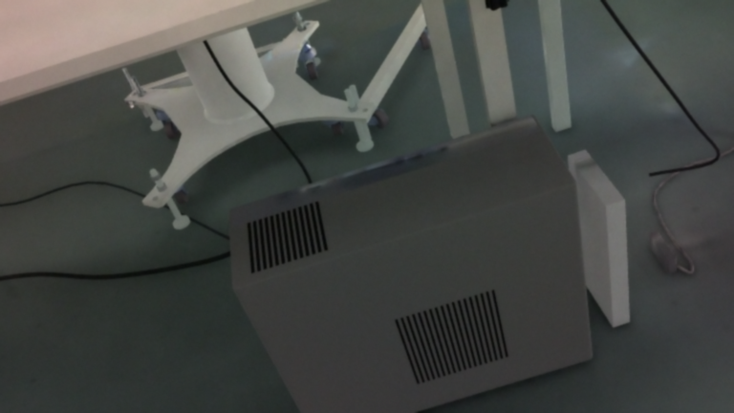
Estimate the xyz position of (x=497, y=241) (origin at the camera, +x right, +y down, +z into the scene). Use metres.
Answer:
(0.186, 0.050, 1.103)

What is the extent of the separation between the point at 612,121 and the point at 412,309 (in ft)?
2.852

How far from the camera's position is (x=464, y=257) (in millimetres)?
1112

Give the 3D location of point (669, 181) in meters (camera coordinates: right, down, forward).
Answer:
(0.627, -0.053, 1.601)

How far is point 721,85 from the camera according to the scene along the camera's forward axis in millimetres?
1782

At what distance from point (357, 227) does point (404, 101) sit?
1.002 metres

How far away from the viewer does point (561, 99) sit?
1.751 metres

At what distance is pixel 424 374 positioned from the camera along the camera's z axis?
4.160ft

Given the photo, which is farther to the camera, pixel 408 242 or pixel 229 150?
pixel 229 150

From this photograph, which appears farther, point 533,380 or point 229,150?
point 229,150

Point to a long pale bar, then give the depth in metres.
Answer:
(553, 22), 1.621 metres

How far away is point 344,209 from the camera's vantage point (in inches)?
44.82

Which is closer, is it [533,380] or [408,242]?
[408,242]

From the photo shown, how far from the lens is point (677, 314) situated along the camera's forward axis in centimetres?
136.2

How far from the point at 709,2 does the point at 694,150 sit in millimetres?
608

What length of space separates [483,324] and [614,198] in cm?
28.1

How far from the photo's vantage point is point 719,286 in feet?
4.536

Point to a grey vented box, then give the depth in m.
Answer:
(434, 284), 1.137 m

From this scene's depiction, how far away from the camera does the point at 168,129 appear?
2164 millimetres

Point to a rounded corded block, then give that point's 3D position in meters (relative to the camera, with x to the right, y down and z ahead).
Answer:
[657,238], at (0.546, 0.060, 1.454)
